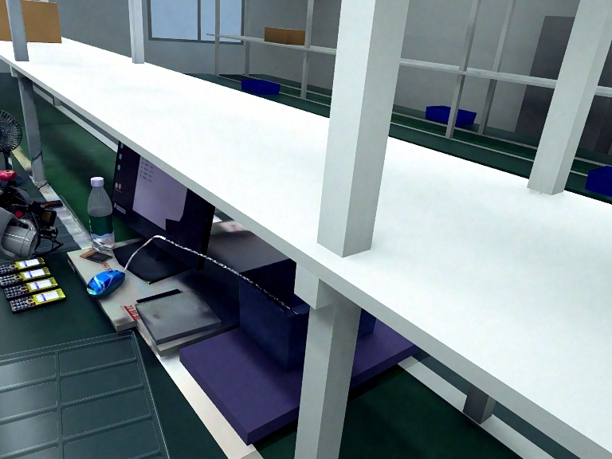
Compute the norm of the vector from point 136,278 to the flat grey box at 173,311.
roughly 0.8ft
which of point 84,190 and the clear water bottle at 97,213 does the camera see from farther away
point 84,190
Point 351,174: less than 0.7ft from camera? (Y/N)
N
